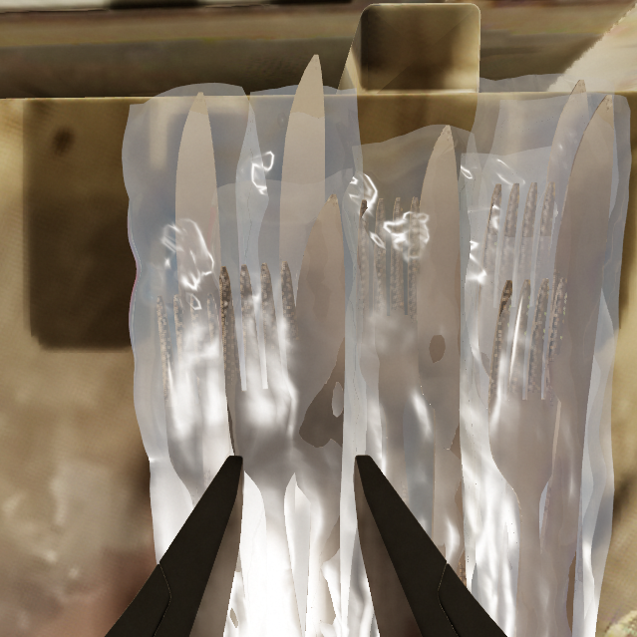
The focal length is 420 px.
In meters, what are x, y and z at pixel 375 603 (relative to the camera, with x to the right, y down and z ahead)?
(0.012, 0.063, 0.107)

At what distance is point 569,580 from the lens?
149 mm

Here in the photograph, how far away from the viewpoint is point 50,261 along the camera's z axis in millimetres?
131

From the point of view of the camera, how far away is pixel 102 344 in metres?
0.138

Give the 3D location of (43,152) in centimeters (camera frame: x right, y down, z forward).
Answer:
(-9.1, -5.5, 12.4)

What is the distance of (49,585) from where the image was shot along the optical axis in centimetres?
15.3

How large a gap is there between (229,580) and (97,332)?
0.084 meters

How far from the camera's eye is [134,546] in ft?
0.501

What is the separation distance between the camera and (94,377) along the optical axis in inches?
5.51

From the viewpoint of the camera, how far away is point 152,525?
152mm

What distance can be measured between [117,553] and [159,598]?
89mm

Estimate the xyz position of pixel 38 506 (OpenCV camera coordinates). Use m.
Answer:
(-0.098, 0.063, 0.147)

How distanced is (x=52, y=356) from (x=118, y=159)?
69 millimetres

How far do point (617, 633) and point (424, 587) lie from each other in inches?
5.26

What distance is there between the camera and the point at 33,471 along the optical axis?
145 millimetres

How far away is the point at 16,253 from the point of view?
13.0 centimetres

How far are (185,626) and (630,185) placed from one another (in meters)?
0.169
